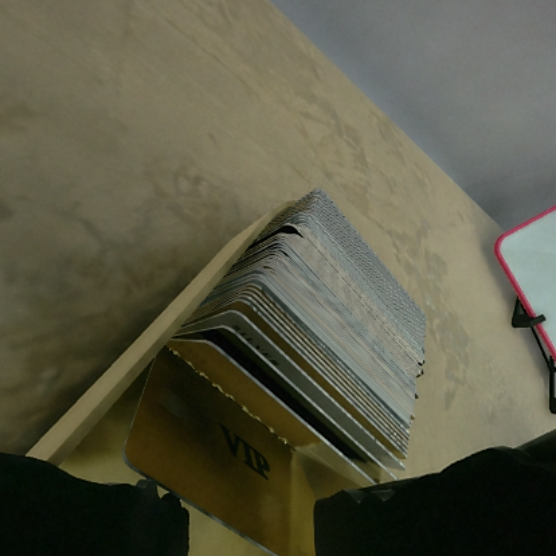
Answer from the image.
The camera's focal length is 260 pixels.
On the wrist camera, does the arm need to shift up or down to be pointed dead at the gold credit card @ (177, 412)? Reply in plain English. Go up.
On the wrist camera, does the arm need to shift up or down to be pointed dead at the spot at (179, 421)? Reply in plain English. Go up.
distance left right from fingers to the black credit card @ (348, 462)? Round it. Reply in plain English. About 3 cm right, I think.
